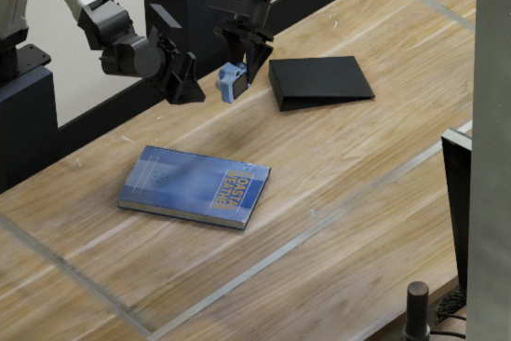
(1) depth from camera for the blue book
(Unit: feet) Leave out the unit.
Solution: 14.2
(2) how big is the blue book lengthwise
(Unit: feet) Leave out the unit.
Solution: 0.8
